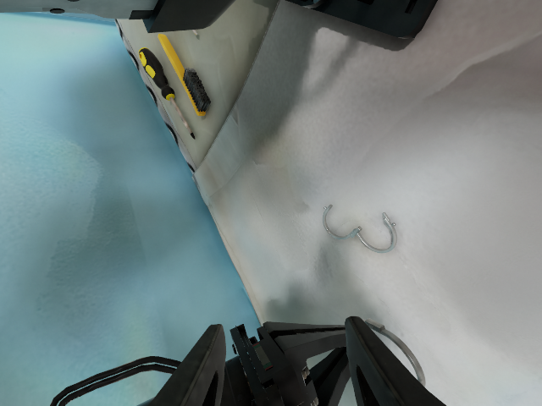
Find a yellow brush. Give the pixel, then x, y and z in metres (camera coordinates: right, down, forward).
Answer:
(198, 105), at (-0.117, -0.158, 0.384)

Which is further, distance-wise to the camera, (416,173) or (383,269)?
(383,269)

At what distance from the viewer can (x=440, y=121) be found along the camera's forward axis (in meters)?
0.166

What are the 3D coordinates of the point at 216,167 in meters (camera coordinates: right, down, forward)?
(-0.096, -0.062, 0.418)

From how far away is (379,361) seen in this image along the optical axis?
0.067 m

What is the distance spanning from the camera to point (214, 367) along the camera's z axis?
0.078m

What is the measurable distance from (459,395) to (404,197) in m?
0.193

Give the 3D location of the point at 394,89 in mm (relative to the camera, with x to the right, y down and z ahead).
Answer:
(93, -86, 180)

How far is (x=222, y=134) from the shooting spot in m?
0.382

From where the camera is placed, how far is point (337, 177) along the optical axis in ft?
0.826

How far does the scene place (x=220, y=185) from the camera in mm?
423

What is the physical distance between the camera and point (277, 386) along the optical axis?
128mm

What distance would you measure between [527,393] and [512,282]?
0.309ft

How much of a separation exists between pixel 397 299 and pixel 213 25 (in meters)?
0.410

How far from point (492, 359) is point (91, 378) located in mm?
287

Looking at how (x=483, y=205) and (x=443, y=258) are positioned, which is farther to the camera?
(x=443, y=258)

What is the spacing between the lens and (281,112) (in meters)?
0.282

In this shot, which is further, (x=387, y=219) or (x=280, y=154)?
(x=280, y=154)
